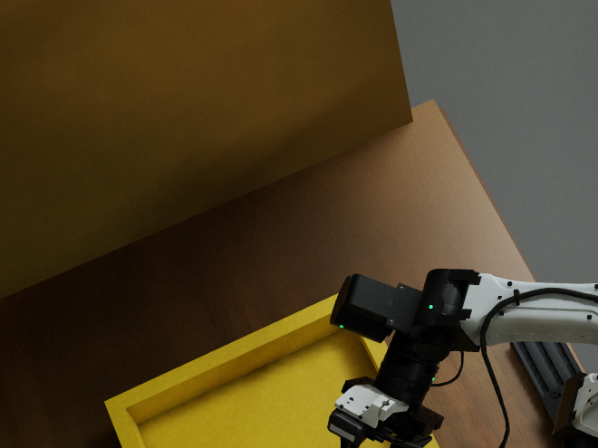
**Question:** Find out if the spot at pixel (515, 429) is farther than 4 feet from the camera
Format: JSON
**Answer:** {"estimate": true}

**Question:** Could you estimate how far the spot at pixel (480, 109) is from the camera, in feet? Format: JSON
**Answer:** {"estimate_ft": 10.1}

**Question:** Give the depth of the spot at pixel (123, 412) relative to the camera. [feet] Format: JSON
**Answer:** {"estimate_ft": 6.5}

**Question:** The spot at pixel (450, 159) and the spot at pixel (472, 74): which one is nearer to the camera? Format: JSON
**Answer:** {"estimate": "spot at pixel (450, 159)"}

